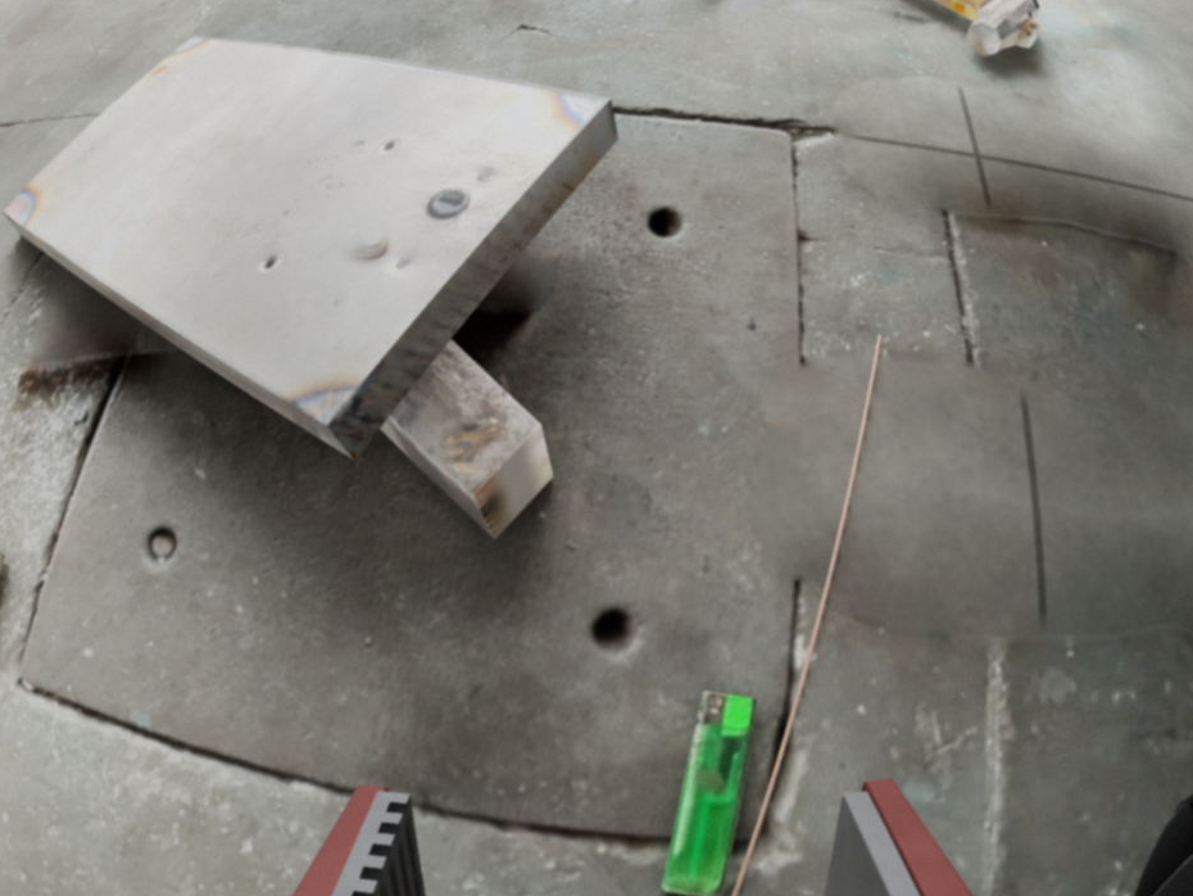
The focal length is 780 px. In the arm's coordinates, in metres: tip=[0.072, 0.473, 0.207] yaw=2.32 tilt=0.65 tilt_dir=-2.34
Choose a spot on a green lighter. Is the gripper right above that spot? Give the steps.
Green lighter: pixel (702, 849)
Where the gripper would land: (632, 818)
Offset right in the image ≈ 0.026 m
Offset up in the image ≈ -0.013 m
Image right, in the arm's axes = (cos(yaw), sin(yaw)) = (cos(2.32), sin(2.32)) = (-0.681, 0.732)
Image up, in the arm's axes = (-sin(yaw), cos(yaw)) = (-0.732, -0.681)
Move = offset right × image right + offset up × image up = 0.026 × (-0.681, 0.732) + (-0.013) × (-0.732, -0.681) = (-0.008, 0.028) m
New position = tip + move = (0.072, 0.473) + (-0.008, 0.028) = (0.064, 0.501) m
Distance to move = √((-0.008)² + 0.028²) = 0.029 m
Lined up (within 0.02 m)? 0.029 ≥ 0.02, so no
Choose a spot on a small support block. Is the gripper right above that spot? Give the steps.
Small support block: pixel (461, 410)
Where the gripper would land: (632, 818)
Offset right in the image ≈ -0.066 m
Offset up in the image ≈ 0.151 m
Image right, in the arm's axes = (cos(yaw), sin(yaw)) = (cos(2.32), sin(2.32)) = (-0.681, 0.732)
Image up, in the arm's axes = (-sin(yaw), cos(yaw)) = (-0.732, -0.681)
Move = offset right × image right + offset up × image up = -0.066 × (-0.681, 0.732) + 0.151 × (-0.732, -0.681) = (-0.066, -0.151) m
New position = tip + move = (0.072, 0.473) + (-0.066, -0.151) = (0.006, 0.322) m
Distance to move = √((-0.066)² + (-0.151)²) = 0.165 m
Lined up (within 0.02 m)? 0.165 ≥ 0.02, so no
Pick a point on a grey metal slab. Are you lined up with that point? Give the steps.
Grey metal slab: pixel (252, 253)
Where the gripper would land: (632, 818)
Offset right in the image ≈ -0.172 m
Offset up in the image ≈ 0.227 m
Image right, in the arm's axes = (cos(yaw), sin(yaw)) = (cos(2.32), sin(2.32)) = (-0.681, 0.732)
Image up, in the arm's axes = (-sin(yaw), cos(yaw)) = (-0.732, -0.681)
Move = offset right × image right + offset up × image up = -0.172 × (-0.681, 0.732) + 0.227 × (-0.732, -0.681) = (-0.049, -0.280) m
New position = tip + move = (0.072, 0.473) + (-0.049, -0.280) = (0.023, 0.193) m
Distance to move = √((-0.049)² + (-0.280)²) = 0.284 m
Lined up (within 0.02 m)? 0.284 ≥ 0.02, so no
